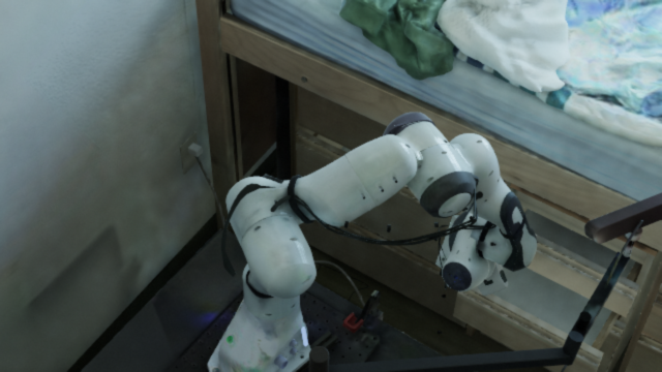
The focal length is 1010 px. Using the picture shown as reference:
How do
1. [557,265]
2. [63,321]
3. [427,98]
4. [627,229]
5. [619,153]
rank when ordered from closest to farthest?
[627,229], [619,153], [427,98], [557,265], [63,321]

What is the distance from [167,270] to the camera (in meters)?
3.056

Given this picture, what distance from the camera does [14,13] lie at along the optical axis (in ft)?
6.684

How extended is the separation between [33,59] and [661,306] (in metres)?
1.579

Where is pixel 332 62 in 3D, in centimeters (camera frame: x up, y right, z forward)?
(29.5, 0.4, 241.8)

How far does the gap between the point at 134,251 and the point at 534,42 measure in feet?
4.263

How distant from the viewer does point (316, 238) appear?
3.144 meters

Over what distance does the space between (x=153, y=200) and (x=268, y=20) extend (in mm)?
670

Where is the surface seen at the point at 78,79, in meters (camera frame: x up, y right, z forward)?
(0.243, -0.575, 2.302)

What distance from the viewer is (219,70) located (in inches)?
103.89

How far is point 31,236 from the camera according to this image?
7.853ft

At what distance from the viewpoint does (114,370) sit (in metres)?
2.083

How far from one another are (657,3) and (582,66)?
303mm

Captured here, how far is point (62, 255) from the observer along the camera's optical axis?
8.337ft

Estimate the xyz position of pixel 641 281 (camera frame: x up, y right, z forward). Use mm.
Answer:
(-232, 754, 2457)

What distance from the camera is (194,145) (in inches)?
112.23

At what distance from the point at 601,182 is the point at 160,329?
991 millimetres

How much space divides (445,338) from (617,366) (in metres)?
0.503

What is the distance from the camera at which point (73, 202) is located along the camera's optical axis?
8.163 feet

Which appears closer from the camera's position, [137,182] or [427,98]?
[427,98]

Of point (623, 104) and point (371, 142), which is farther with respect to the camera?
point (623, 104)

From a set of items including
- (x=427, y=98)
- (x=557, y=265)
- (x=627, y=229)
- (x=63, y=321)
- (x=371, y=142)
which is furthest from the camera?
(x=63, y=321)

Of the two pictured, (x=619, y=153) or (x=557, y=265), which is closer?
(x=619, y=153)
